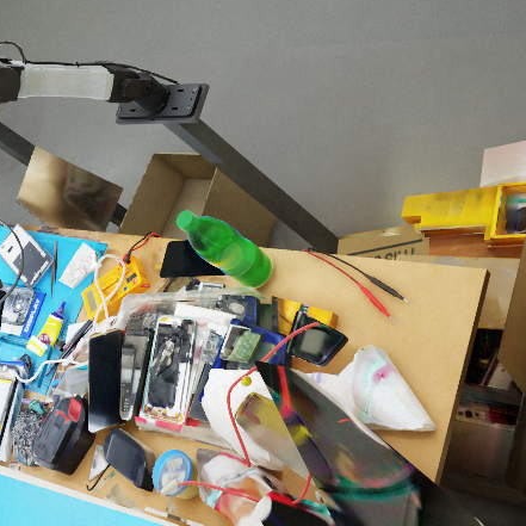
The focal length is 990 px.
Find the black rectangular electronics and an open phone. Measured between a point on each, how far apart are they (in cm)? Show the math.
Black rectangular electronics: at (141, 463), depth ~ 158.3 cm
Open phone: at (180, 377), depth ~ 161.1 cm
Gap in the image plane ~ 14.7 cm
Depth gap = 161.1 - 158.3 = 2.8 cm
Total distance = sqrt(gap in the image plane**2 + depth gap**2) = sqrt(14.7**2 + 2.8**2) = 15.0 cm
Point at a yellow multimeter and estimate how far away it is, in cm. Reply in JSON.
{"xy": [128, 286], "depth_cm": 176.6}
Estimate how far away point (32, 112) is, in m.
3.46
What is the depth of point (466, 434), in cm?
200.6
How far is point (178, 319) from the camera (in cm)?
165.5
